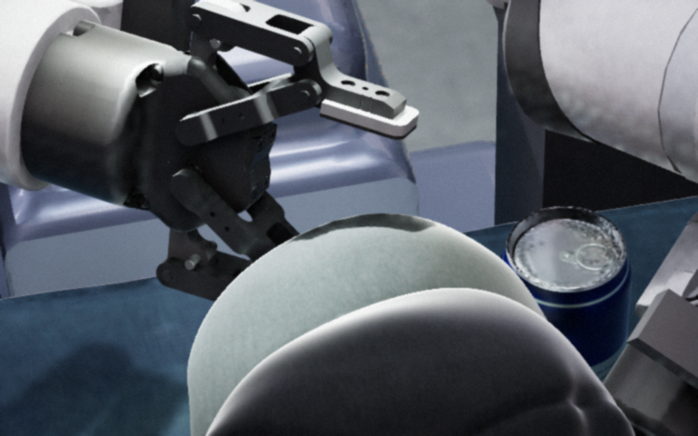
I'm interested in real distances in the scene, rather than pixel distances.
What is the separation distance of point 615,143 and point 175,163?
0.641ft

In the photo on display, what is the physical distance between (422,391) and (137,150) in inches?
10.21

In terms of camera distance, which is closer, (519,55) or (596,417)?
(596,417)

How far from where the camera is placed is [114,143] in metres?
0.948

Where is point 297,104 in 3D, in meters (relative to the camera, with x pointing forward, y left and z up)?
(0.930, 0.022, 0.048)

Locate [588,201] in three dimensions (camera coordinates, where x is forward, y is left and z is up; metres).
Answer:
(1.405, -0.153, 0.011)

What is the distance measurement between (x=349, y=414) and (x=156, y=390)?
427mm

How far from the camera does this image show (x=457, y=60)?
2.570 metres

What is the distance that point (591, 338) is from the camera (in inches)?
41.95

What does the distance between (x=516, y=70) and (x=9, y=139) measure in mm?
228

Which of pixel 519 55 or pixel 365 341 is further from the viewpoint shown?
pixel 519 55

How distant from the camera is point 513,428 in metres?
0.757

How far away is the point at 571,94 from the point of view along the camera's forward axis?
0.974 meters

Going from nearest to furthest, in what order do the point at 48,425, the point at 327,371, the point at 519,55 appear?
the point at 327,371
the point at 519,55
the point at 48,425

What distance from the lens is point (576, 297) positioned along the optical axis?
1.050m

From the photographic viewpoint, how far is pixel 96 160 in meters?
0.952

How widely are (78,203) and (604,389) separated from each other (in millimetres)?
606

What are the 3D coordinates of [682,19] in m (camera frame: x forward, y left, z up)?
(0.930, -0.141, 0.084)

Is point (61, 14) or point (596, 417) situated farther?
point (61, 14)

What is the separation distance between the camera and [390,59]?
2.575m

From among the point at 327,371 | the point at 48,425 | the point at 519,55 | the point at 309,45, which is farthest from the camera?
the point at 48,425

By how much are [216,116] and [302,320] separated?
0.338 ft

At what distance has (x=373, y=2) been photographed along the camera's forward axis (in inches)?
104.57
